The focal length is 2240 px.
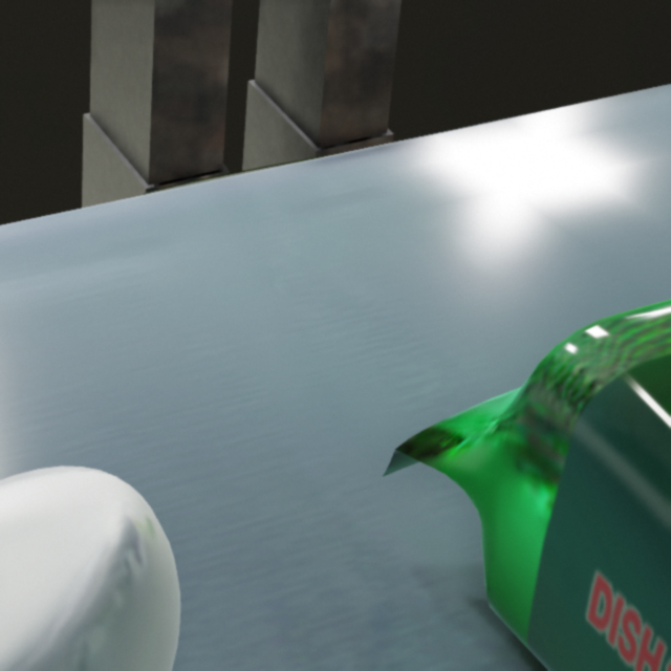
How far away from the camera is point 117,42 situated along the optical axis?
1081 millimetres

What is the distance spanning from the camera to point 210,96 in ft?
3.532

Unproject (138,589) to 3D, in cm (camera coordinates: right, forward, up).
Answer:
(-2.5, 28.0, -3.2)

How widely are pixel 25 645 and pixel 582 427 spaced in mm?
84

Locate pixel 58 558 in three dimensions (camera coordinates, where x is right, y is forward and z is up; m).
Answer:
(-0.035, 0.285, -0.028)

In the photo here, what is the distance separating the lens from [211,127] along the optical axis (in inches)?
42.81

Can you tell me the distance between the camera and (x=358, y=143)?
113.7 centimetres

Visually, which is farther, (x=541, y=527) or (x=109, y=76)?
(x=109, y=76)

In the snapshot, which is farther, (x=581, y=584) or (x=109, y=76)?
(x=109, y=76)

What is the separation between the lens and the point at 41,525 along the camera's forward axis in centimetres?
29.3

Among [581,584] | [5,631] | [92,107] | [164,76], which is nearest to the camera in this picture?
[5,631]

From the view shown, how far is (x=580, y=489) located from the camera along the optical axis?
1.028ft

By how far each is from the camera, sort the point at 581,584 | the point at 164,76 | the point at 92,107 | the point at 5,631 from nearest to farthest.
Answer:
the point at 5,631
the point at 581,584
the point at 164,76
the point at 92,107

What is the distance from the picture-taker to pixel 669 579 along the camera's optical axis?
0.300 metres

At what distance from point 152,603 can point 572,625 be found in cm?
7.1

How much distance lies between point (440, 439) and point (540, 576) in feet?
0.088

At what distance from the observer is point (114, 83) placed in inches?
43.16

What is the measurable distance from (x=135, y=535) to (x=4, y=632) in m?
0.020

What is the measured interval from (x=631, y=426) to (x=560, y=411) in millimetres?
13

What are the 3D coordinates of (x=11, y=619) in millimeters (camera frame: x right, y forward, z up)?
(-41, 281, -36)

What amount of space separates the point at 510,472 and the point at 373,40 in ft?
2.615

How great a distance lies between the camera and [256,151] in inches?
46.80

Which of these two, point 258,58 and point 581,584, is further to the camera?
point 258,58
